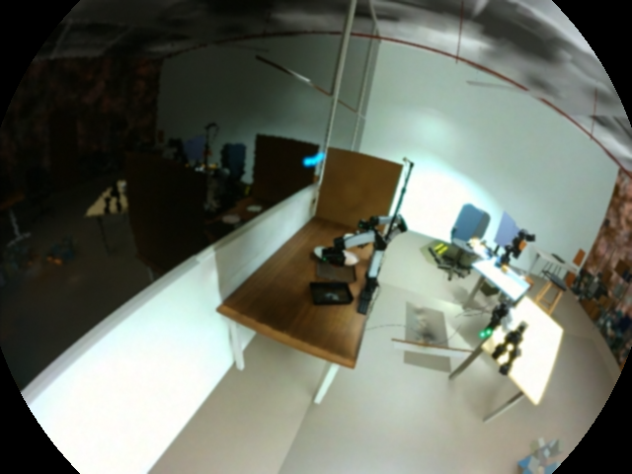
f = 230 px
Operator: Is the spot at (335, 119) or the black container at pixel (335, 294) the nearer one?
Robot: The black container at pixel (335, 294).
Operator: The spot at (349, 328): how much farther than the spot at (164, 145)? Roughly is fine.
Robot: 0.6 m.
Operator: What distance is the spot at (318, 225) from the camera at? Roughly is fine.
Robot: 2.4 m.
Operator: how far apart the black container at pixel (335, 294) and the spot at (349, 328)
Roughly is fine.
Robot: 0.3 m.
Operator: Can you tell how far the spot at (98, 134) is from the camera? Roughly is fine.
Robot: 0.4 m.
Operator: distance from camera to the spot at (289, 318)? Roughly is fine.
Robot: 1.2 m.
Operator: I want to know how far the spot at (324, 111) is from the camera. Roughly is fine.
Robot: 1.9 m.
